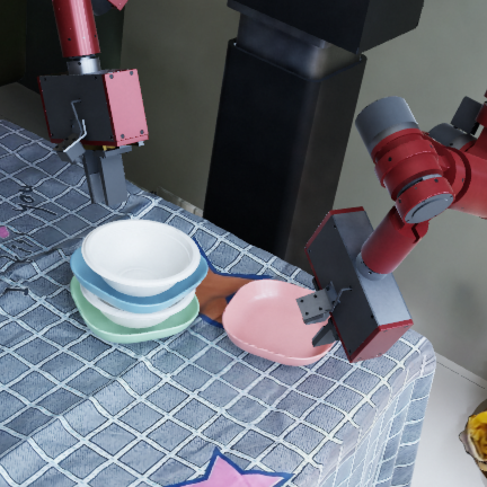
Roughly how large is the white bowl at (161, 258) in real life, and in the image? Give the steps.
Physical size ~ 13.6 cm
Opposite edges: (83, 258), (200, 258)
Size in the image = 200 - 83 = 117 px
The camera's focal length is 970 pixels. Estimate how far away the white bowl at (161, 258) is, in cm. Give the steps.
Distance = focal length * physical size / size in the image = 970 * 13.6 / 117 = 112.8 cm
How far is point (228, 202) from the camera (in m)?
1.55
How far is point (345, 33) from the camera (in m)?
1.32
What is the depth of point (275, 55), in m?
1.41
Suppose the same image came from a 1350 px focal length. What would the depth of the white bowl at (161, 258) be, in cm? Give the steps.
Distance = focal length * physical size / size in the image = 1350 * 13.6 / 117 = 156.9 cm
